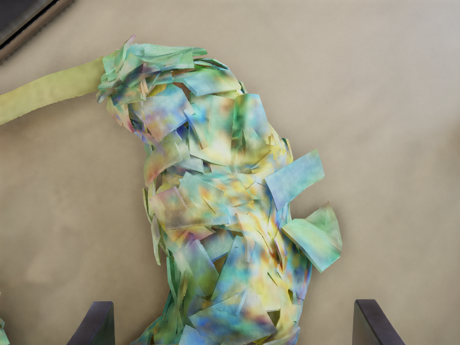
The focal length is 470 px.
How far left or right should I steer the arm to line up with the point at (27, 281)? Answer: Something like 4.0 inches left.
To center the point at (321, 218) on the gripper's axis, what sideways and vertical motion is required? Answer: You'd move 1.6 inches right and 0.9 inches up.
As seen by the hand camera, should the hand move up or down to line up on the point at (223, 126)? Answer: Shift up.
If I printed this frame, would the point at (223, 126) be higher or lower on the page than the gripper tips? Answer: The point at (223, 126) is higher in the frame.
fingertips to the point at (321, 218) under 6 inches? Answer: Yes
